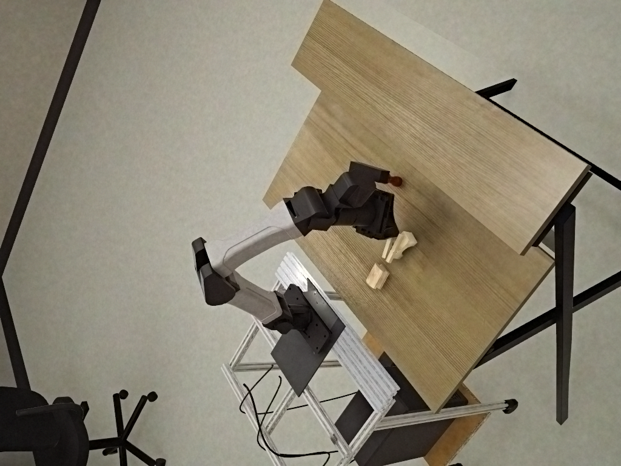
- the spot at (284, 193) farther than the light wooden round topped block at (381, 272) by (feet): 1.1
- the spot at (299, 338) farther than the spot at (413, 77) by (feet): 1.1
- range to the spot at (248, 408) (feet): 5.5
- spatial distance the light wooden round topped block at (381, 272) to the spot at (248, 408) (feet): 2.0
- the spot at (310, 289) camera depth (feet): 5.0
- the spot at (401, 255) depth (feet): 4.4
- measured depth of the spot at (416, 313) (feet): 4.2
